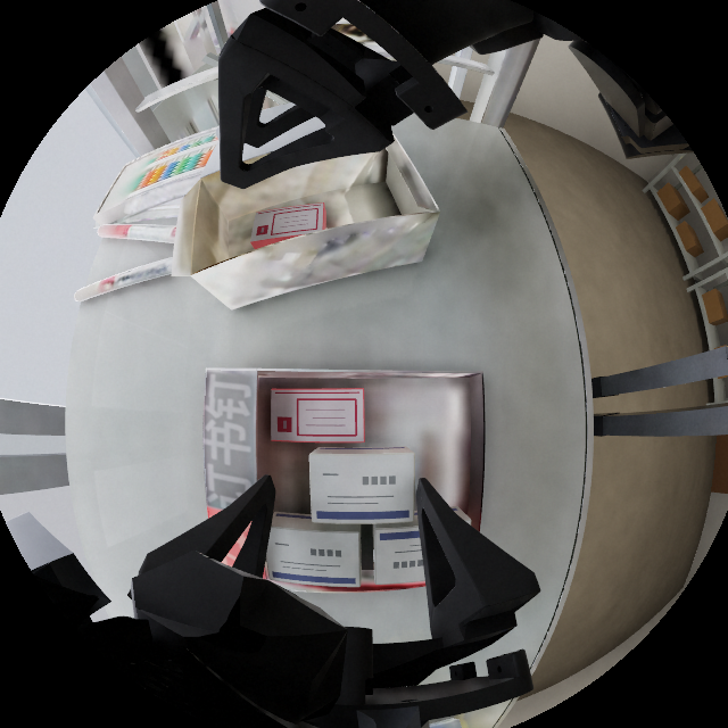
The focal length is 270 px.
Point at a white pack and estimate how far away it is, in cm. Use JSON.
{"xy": [375, 482], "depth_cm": 12.7}
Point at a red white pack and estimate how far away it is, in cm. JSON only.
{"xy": [314, 411], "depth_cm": 14.6}
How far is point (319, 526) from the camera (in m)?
0.128
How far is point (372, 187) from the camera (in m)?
0.189
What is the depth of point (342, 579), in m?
0.117
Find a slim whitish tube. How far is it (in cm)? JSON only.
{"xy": [104, 283], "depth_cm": 16.5}
